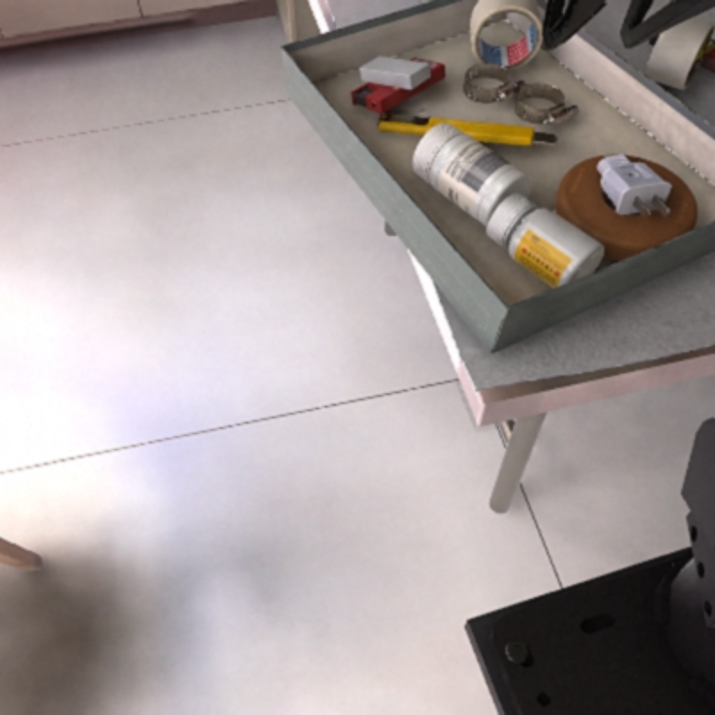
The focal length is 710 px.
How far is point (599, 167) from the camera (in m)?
0.462
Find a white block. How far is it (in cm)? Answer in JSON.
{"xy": [397, 67], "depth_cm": 53.2}
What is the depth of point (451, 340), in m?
0.440
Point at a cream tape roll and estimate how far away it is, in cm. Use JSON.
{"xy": [517, 52], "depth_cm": 56.9}
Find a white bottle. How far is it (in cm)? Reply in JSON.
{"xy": [562, 249], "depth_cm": 41.1}
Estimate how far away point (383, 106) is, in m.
0.524
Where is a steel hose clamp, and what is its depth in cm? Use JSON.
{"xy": [504, 75], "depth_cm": 55.5}
